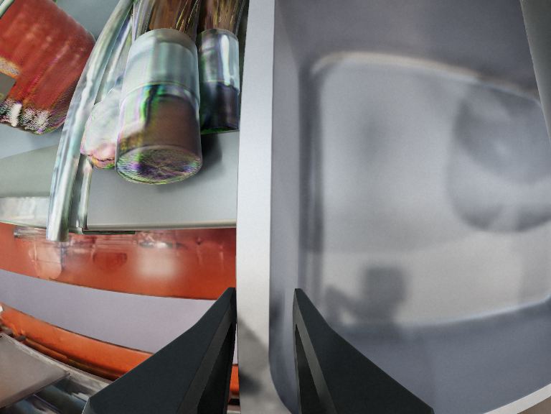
relative depth the surface at (227, 103) wrt the bamboo wok brush located at (157, 116) (meters): 0.06
which farther the surface at (284, 365) vs the surface at (527, 248): surface at (527, 248)
line length the bamboo wok brush located at (157, 116) to the surface at (306, 97) (meters): 0.11
estimated depth of the surface at (122, 371) (meters): 1.03
estimated depth of the surface at (44, 264) (meters): 1.14
range to the surface at (306, 97) (meters): 0.19
distance from camera to the surface at (107, 73) (meters): 0.22
